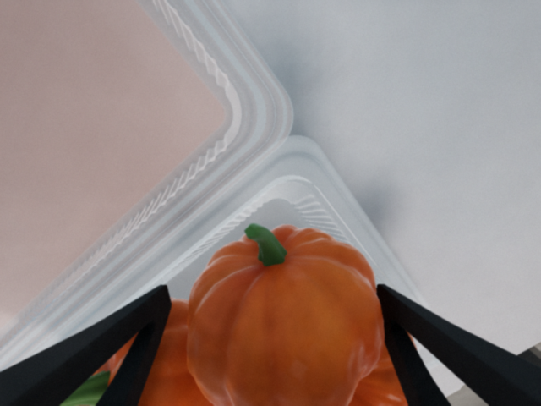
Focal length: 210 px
right shift needed to reach the surface at (418, 278)? Format: JSON
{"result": true}
What offset, measured in the gripper's frame, separates the fingertips from the surface at (534, 138) in inches? Format: JSON Use signs: + is right and down and forward.
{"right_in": 6.7, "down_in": -2.6, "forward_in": 2.6}
Is the surface at (535, 110) on the gripper's right or left side? Format: JSON
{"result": "right"}
